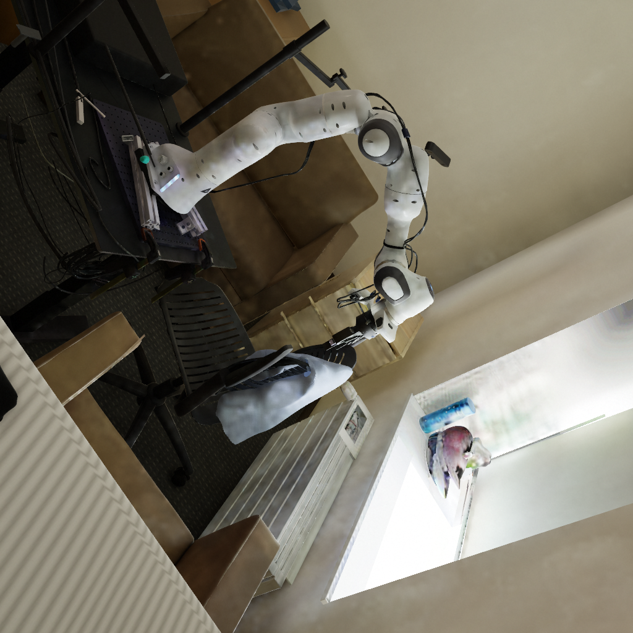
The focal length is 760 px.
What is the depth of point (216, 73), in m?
3.434
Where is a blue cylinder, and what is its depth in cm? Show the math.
Location: (468, 406)
Edge pixels: (420, 427), (473, 403)
Span in pixels = √((473 - 420)² + (427 - 403)²) = 58 px
True span ≈ 23.1 cm
Depth = focal length × true span / span in pixels = 760 × 23.1 / 58 = 302.7 cm
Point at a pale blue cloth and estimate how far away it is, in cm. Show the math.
Location: (277, 404)
Edge pixels: (222, 426), (328, 361)
Span in pixels = √((328 - 222)² + (426 - 361)²) = 124 px
True span ≈ 40.8 cm
Depth = focal length × true span / span in pixels = 760 × 40.8 / 124 = 250.1 cm
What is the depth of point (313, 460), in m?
2.664
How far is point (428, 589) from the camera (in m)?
1.795
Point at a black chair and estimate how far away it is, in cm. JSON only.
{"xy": [191, 389], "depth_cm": 242.1}
